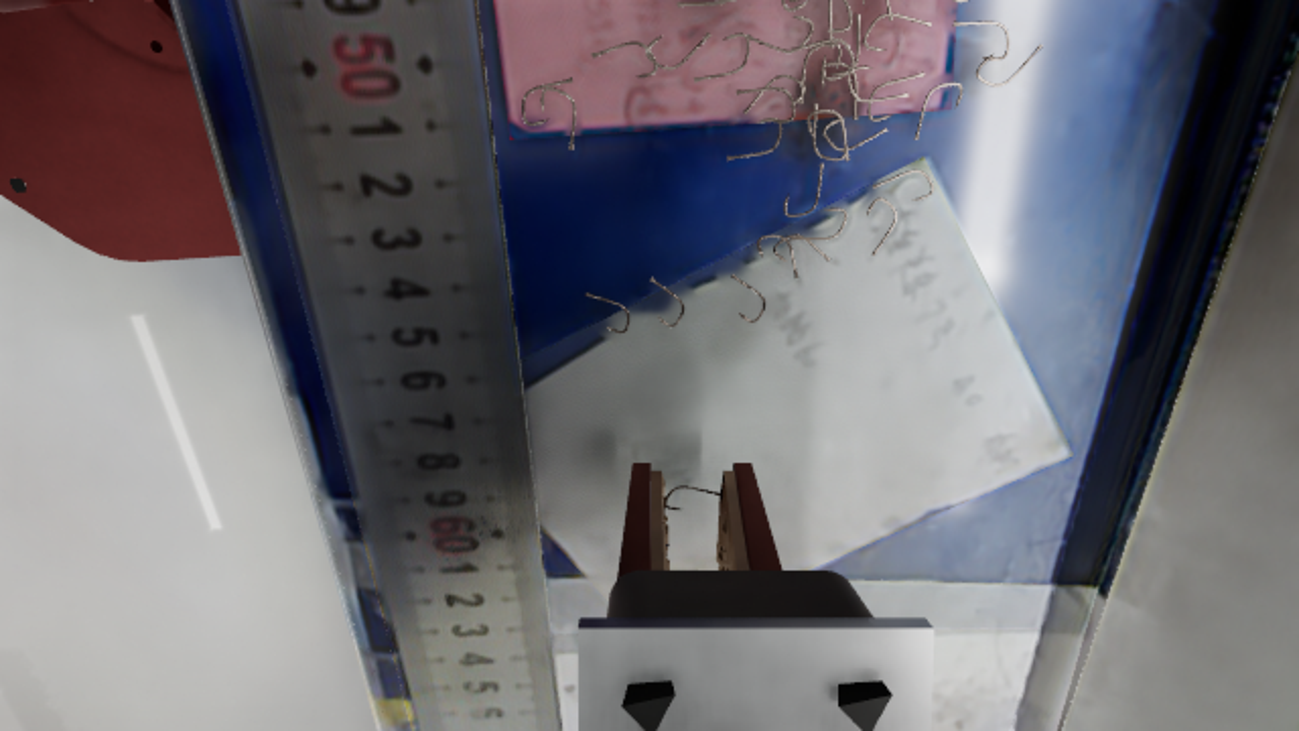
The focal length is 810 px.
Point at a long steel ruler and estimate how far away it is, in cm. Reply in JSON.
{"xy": [354, 88], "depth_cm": 13.6}
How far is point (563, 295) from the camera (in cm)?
15.6
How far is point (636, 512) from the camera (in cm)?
13.9
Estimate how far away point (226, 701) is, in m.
1.335
